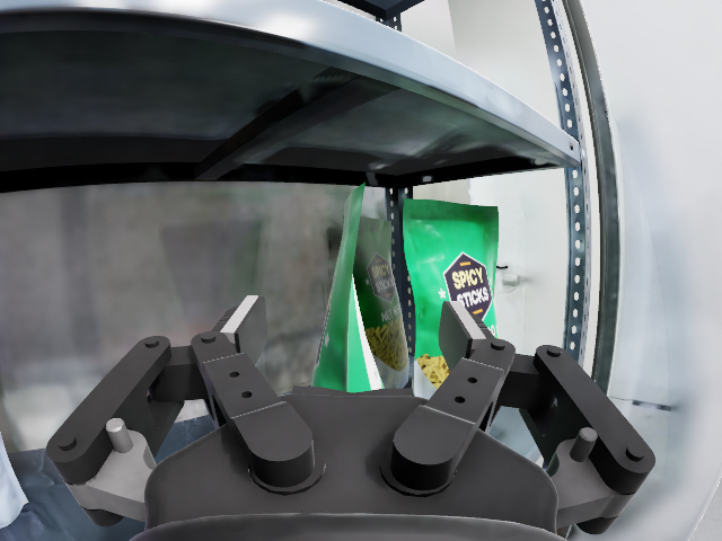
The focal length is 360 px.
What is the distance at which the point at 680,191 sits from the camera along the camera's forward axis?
1.262 ft

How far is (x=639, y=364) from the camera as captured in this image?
1.505 feet

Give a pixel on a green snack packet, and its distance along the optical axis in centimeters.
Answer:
[346,337], 19.3 centimeters

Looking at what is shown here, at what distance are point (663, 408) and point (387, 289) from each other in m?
0.536

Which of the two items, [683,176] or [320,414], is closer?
[320,414]

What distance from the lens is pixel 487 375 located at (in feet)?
0.269

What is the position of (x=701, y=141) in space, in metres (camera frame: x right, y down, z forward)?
(0.525, -0.199, 0.341)

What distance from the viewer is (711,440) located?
337mm

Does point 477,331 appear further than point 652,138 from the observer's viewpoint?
No

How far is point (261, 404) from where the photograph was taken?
0.229 ft

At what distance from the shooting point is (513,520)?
47mm

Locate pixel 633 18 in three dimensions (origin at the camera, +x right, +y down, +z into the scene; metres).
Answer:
(0.470, -0.435, 0.371)

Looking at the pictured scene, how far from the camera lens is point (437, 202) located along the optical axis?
37.3cm

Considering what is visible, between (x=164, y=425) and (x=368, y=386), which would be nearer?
(x=164, y=425)

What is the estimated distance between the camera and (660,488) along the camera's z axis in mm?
399

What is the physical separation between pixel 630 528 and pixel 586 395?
76.9cm

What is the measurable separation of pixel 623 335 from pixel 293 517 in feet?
2.125

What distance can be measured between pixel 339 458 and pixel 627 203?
61.1 centimetres
